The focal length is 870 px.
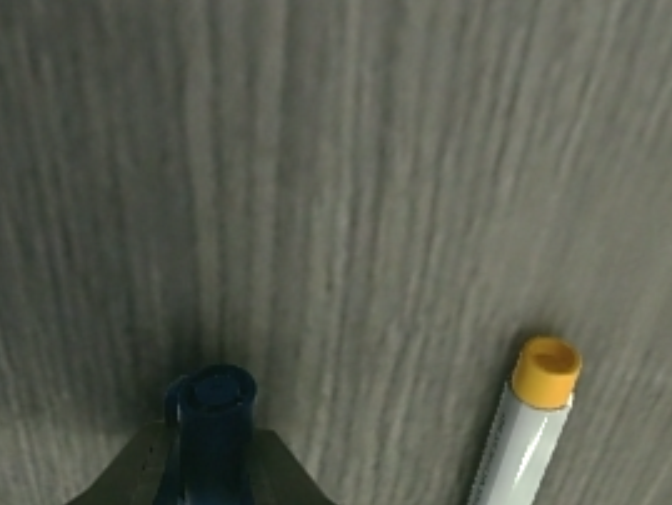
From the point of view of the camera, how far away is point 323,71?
0.359ft

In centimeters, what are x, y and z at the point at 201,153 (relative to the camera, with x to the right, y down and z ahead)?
(-1.8, -1.3, 11.5)

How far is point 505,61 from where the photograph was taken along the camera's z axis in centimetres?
11.1

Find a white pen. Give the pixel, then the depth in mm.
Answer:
[543,368], 135 mm

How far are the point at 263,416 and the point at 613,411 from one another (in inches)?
2.37

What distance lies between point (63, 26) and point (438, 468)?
0.105 m

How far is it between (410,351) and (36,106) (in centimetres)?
7.0

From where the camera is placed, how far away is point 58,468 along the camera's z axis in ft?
0.511

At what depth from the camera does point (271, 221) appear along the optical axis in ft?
0.404

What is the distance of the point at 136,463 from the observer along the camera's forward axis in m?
0.117

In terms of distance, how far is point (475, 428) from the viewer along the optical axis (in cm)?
15.6

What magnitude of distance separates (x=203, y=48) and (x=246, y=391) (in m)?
0.054

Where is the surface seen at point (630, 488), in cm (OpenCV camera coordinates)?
(5.5, 4.5, 17.1)

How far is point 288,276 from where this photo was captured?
0.130m

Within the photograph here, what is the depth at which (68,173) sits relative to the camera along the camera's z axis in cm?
11.5

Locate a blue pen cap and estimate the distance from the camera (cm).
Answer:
[211,501], 14.0 cm
